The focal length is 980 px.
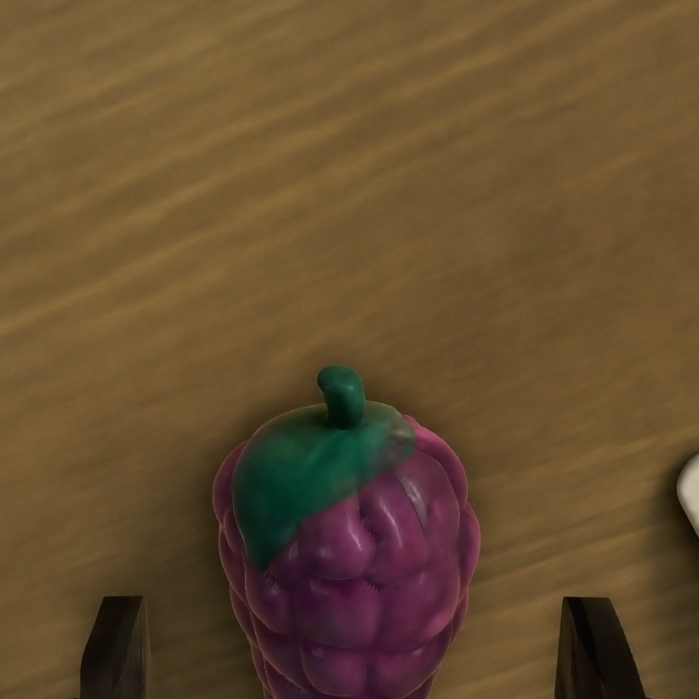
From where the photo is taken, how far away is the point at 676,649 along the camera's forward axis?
0.21 metres

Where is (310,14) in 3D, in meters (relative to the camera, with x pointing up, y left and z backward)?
(0.058, 0.007, -0.171)

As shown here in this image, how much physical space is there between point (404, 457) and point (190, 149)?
0.224 feet

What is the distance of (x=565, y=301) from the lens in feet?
0.61

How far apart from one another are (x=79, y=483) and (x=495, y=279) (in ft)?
0.29

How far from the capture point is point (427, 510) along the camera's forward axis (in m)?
0.15

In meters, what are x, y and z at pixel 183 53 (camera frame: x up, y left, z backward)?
(0.052, 0.029, -0.172)

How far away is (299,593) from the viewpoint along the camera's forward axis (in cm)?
15.0

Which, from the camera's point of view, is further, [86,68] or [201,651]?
[201,651]

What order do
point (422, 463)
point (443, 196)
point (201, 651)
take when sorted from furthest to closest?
point (201, 651), point (443, 196), point (422, 463)

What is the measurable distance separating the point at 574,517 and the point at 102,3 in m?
0.13

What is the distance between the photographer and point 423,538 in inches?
5.93

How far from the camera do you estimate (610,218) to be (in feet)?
0.60

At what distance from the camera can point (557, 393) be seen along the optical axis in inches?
7.50

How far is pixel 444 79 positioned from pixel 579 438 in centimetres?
7.4

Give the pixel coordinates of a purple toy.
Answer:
(358, 525)

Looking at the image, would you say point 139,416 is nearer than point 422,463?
No

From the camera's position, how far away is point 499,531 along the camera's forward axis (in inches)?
7.77
